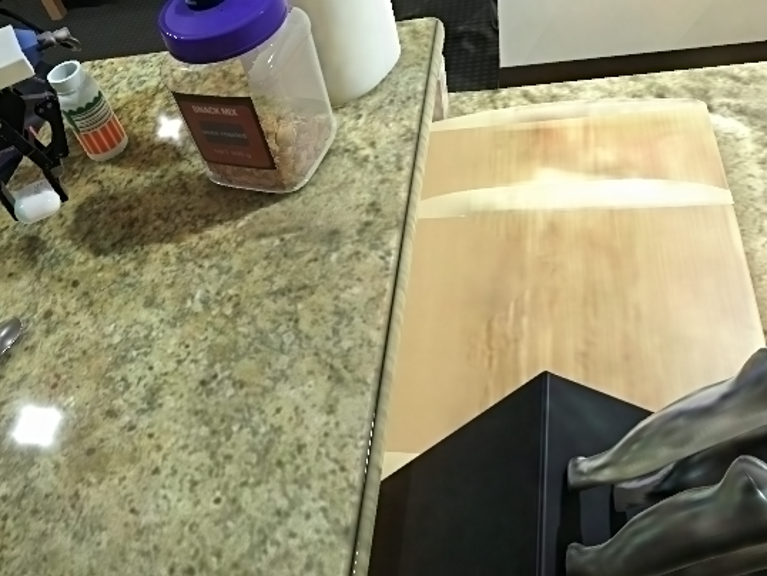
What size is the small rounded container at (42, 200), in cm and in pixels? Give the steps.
Physical size ≈ 4.4 cm
Opposite edges: (14, 210), (56, 192)
Apparent size = √((56 − 14)² + (210 − 192)²) = 46 px
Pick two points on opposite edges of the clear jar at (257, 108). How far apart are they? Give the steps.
Physical size ≈ 14.0 cm
Opposite edges: (238, 56), (290, 192)
Apparent size = √((290 − 238)² + (192 − 56)²) = 146 px
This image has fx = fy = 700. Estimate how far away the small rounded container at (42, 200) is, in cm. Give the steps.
Distance from the camera = focal length × physical size / apparent size = 700 × 4.4 / 46 = 67.0 cm
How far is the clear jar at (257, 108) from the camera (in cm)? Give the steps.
Distance from the camera = focal length × physical size / apparent size = 700 × 14.0 / 146 = 67.1 cm
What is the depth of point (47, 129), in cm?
89.1
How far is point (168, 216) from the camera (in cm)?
73.1
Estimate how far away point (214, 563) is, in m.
0.49
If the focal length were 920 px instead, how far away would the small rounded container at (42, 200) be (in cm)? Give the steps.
Distance from the camera = focal length × physical size / apparent size = 920 × 4.4 / 46 = 88.0 cm
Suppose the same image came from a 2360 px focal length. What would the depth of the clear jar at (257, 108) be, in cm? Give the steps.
Distance from the camera = focal length × physical size / apparent size = 2360 × 14.0 / 146 = 226.3 cm
